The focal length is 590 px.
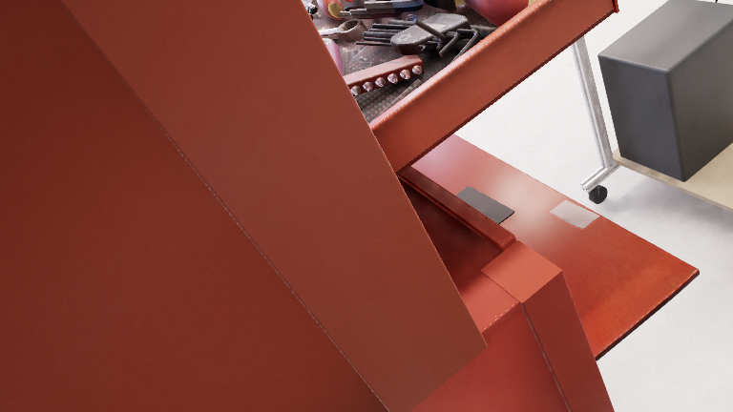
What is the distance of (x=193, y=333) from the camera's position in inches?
10.12

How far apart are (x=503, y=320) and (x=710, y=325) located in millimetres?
829

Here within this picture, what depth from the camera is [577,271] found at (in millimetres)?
588

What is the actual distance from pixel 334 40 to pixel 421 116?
0.687ft

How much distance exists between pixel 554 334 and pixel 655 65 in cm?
79.9

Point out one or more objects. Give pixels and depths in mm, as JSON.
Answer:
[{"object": "red bit holder", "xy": [412, 70], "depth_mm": 374}, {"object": "open tool drawer", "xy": [462, 91], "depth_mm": 315}]

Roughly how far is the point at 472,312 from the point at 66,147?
0.259 meters

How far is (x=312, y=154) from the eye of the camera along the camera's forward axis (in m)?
0.246

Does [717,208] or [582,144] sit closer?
[717,208]

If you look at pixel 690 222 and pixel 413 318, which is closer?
pixel 413 318

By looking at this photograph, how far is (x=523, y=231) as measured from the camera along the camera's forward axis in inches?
25.96

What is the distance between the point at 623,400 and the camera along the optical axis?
98.1cm

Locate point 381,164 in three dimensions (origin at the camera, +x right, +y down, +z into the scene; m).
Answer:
(0.007, -0.019, 0.264)

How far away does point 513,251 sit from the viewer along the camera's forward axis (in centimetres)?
39.7

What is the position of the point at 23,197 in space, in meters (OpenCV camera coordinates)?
(-0.120, -0.003, 0.204)

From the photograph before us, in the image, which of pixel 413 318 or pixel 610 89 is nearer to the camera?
pixel 413 318

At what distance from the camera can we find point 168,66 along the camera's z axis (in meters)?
0.206

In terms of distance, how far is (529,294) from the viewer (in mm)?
365
